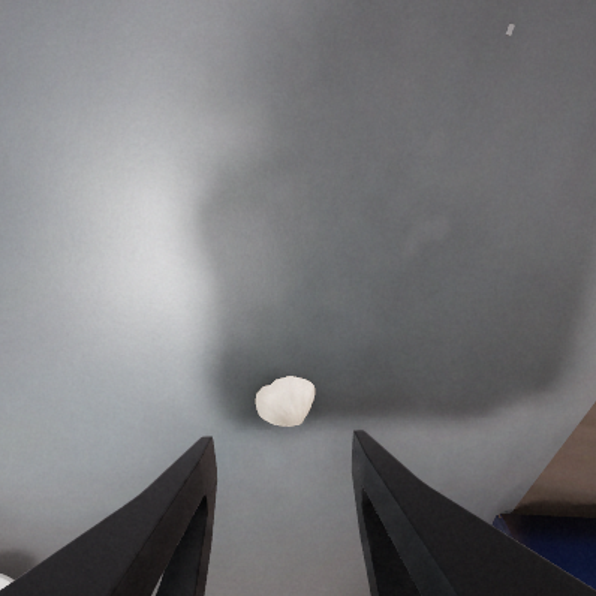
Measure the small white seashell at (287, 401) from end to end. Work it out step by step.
Real span ≈ 1.8 cm
Edges: (256, 401), (312, 401)
Span in pixels = 312 − 256 = 56 px
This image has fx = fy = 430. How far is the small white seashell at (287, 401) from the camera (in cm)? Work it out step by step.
Depth = focal length × real span ÷ span in pixels = 430 × 1.8 ÷ 56 = 13.8 cm
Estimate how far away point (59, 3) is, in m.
0.090
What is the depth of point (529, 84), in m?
0.101
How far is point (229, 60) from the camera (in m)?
0.096
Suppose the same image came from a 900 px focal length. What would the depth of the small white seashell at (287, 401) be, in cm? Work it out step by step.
Depth = focal length × real span ÷ span in pixels = 900 × 1.8 ÷ 56 = 28.9 cm
